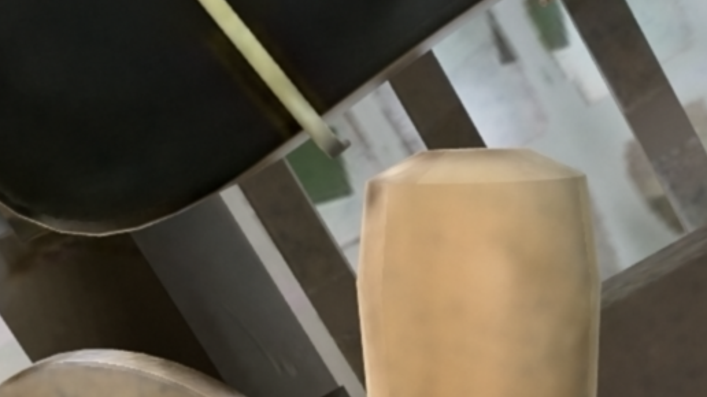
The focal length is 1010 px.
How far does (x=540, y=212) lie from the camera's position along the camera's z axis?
0.271ft

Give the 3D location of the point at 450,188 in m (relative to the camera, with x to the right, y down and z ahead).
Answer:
(0.008, -0.001, 0.082)

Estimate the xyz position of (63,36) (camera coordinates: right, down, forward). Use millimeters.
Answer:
(-35, -20, 129)

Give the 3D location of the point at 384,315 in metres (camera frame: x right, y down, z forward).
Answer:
(0.003, 0.010, 0.086)

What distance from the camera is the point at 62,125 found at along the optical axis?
0.427 ft

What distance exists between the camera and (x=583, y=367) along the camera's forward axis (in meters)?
0.09

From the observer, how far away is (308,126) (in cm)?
12.7

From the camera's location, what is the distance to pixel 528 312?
0.08 m

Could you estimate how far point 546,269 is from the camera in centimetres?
8.2

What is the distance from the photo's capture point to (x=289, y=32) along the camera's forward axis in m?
0.13

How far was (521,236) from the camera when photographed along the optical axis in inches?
3.23

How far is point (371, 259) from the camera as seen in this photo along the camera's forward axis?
0.09 m

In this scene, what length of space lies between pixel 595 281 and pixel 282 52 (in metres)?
0.06
